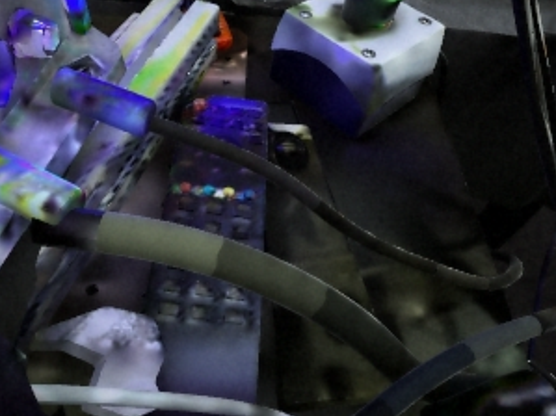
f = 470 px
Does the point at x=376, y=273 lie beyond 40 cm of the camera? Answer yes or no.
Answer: no
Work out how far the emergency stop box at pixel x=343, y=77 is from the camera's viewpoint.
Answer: about 27.9 cm
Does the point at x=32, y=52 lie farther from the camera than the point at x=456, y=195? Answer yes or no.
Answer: no
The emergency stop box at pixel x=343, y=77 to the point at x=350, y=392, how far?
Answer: about 17.2 cm
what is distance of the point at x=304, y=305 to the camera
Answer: about 14.9 cm
